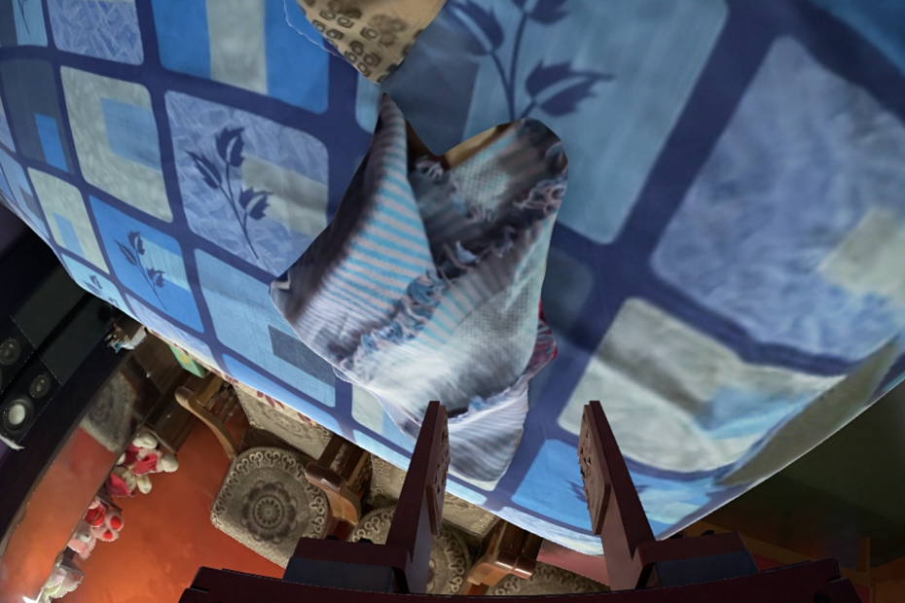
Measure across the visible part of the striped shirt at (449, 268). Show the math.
Actual size ≈ 17.4 cm
Edge pixels: (339, 203), (549, 328)
Apparent size = √((549 - 339)² + (328 - 203)²) = 244 px
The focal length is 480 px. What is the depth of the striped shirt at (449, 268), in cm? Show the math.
Depth = focal length × actual size / apparent size = 480 × 17.4 / 244 = 34.2 cm
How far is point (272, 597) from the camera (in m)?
0.077
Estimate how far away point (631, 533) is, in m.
0.105
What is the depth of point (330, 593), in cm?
7.9
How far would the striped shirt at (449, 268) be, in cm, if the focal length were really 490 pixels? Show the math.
Depth = focal length × actual size / apparent size = 490 × 17.4 / 244 = 34.9 cm
